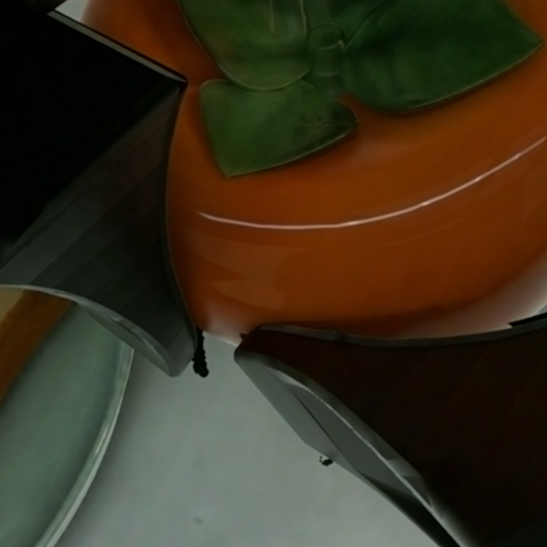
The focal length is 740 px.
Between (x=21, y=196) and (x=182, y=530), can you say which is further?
(x=182, y=530)

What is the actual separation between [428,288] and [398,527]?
0.088m

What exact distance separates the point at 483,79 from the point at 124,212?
0.047 m

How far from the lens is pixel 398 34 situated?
10.1 centimetres

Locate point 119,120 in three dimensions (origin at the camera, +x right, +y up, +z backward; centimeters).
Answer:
(-1.1, 1.1, -5.2)

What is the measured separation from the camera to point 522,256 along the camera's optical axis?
9.1cm

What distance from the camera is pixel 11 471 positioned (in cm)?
17.1

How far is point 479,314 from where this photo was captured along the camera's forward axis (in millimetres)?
94

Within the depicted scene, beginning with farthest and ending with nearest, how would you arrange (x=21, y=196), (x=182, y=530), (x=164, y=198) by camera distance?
(x=182, y=530) > (x=164, y=198) > (x=21, y=196)

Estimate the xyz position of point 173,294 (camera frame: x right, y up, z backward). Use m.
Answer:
(-0.013, -0.003, -0.093)

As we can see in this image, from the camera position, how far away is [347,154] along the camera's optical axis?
9.3 centimetres

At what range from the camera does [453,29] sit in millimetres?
95

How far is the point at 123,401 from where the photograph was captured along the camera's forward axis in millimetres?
183

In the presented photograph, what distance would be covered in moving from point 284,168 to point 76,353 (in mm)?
111

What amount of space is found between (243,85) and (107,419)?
0.084m

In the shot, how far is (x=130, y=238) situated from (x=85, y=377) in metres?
0.118

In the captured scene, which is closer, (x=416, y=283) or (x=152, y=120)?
(x=152, y=120)

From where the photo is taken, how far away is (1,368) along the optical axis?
17.0 cm

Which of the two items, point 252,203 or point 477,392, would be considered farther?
point 252,203

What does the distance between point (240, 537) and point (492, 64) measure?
0.115 m

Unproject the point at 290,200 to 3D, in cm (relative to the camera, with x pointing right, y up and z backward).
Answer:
(0.2, 0.9, -9.2)

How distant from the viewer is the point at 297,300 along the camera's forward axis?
0.095m

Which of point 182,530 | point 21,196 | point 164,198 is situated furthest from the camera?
point 182,530
